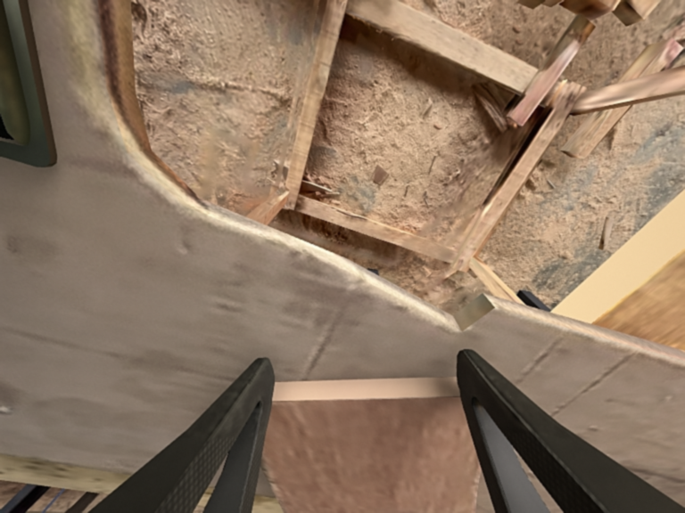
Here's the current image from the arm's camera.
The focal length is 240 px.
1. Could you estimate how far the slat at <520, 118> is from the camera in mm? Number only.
654
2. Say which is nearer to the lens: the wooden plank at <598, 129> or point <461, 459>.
point <461, 459>
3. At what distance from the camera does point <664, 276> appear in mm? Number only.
116
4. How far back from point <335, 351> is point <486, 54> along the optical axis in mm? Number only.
512
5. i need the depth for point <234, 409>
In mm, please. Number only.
69
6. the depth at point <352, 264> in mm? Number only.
87
